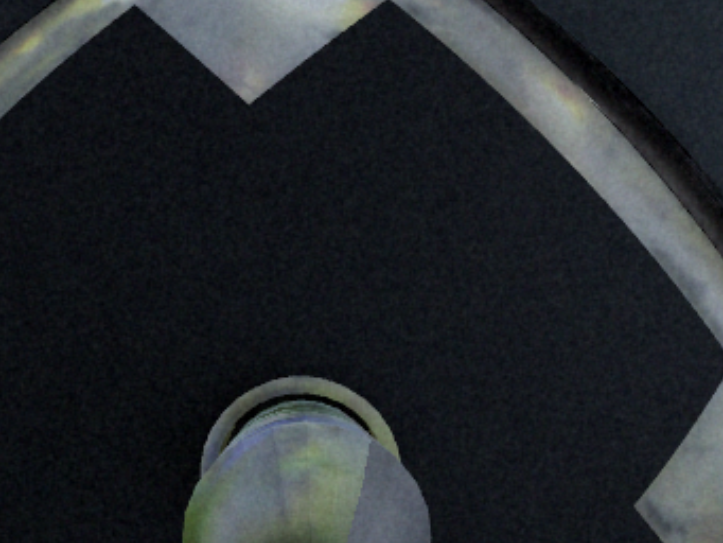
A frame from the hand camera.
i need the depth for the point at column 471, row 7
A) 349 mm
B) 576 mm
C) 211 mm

A) 349 mm

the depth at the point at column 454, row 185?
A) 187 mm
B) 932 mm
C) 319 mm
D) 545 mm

C) 319 mm

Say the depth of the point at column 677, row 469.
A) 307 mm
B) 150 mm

A) 307 mm

